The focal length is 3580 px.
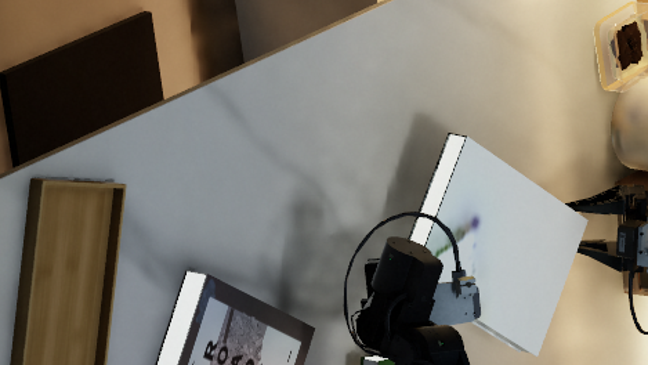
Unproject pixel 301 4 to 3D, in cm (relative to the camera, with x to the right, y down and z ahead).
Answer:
(-3.2, -26.0, 524.5)

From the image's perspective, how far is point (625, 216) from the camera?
4.598 metres

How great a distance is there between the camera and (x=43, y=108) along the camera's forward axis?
16.504 ft

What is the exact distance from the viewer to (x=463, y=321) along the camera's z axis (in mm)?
4289

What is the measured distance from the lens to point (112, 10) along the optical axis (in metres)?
5.134

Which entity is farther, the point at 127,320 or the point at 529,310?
the point at 529,310

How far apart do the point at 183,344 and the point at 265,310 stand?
142 millimetres

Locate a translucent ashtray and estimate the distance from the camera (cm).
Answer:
[629,61], 478.7 cm

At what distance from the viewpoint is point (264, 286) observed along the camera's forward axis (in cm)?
431.5

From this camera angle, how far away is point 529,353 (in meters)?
4.740

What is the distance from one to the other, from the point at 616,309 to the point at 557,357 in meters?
0.140

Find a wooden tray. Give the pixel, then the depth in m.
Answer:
(50,297), 4.028 m

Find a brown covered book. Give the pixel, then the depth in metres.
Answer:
[221,346], 4.212 metres

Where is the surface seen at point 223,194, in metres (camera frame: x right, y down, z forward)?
(-0.119, 0.014, 4.238)

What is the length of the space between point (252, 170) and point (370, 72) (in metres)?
0.239

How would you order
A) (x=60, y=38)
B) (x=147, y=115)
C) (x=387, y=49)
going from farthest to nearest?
(x=60, y=38) → (x=387, y=49) → (x=147, y=115)

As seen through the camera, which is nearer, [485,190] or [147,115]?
[147,115]

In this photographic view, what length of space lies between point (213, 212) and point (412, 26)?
1.348ft

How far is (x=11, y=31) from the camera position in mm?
4986

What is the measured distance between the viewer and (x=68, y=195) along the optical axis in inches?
158.68
